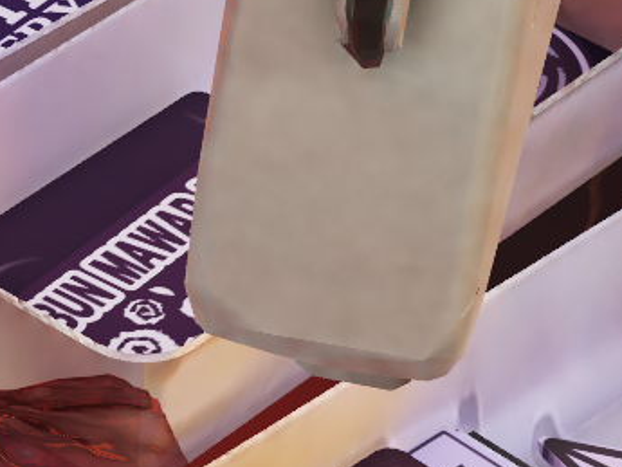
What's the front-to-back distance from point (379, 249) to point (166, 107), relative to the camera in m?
0.444m
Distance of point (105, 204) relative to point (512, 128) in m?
0.408m
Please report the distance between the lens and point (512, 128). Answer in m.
0.575m
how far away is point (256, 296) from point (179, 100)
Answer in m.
0.443m
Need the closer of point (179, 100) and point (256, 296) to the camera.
point (256, 296)
